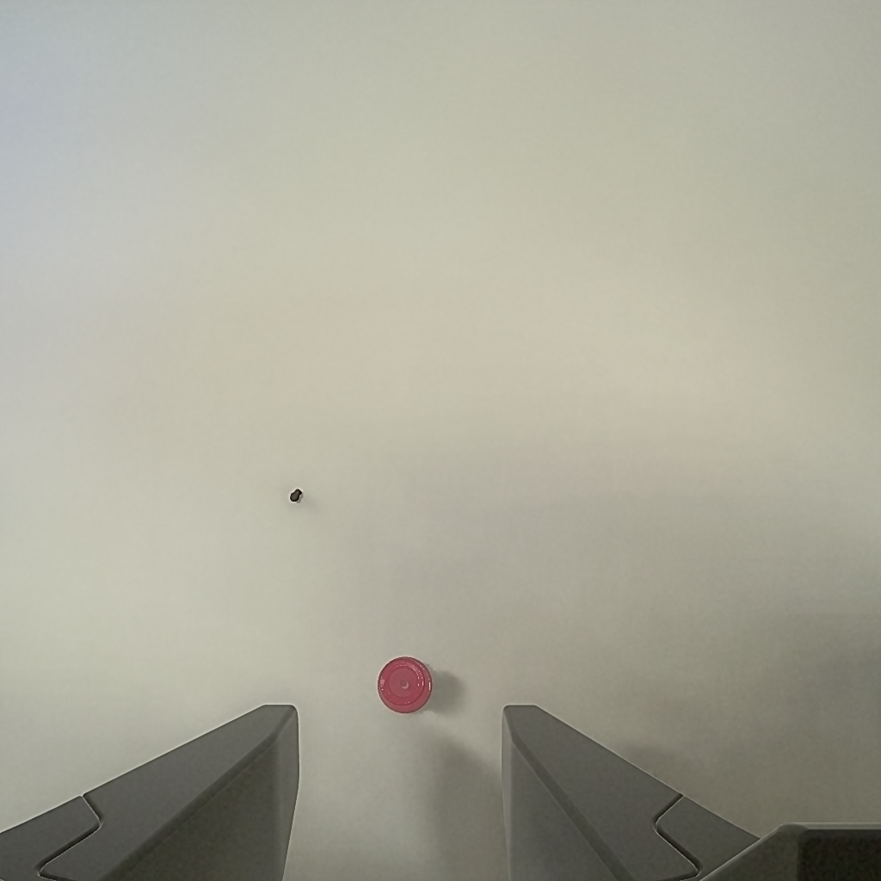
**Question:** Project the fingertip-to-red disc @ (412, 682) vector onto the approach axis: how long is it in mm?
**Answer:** 25

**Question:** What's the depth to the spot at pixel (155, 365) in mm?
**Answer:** 166

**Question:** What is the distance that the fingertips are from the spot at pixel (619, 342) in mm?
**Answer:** 87

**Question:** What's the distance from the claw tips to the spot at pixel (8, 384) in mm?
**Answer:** 104

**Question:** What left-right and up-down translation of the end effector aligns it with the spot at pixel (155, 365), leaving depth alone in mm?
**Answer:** left by 47, then up by 44

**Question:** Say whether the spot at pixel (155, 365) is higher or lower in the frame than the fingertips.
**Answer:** higher

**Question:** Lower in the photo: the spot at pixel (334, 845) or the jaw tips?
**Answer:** the spot at pixel (334, 845)

